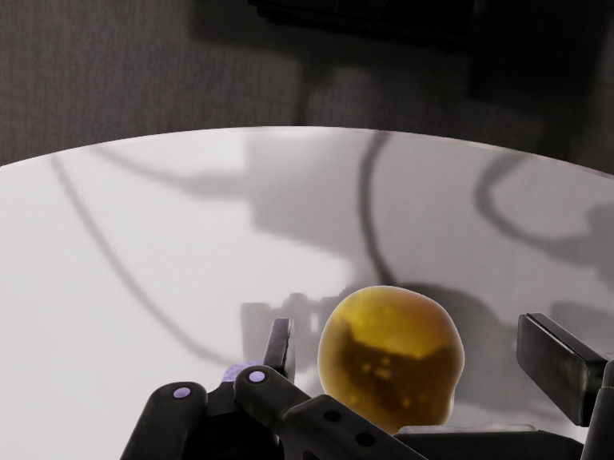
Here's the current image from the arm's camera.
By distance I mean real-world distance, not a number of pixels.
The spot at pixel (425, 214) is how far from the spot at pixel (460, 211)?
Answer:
Looks like 1.6 centimeters.
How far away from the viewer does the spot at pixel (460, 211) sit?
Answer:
18.2 centimeters from the camera.
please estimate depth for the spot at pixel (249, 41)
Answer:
Approximately 86.9 centimeters.
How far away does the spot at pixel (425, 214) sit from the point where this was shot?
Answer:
Roughly 18.3 centimeters from the viewpoint.
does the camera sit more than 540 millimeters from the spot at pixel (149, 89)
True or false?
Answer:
true
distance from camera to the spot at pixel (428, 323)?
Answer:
14.6 centimeters or so.
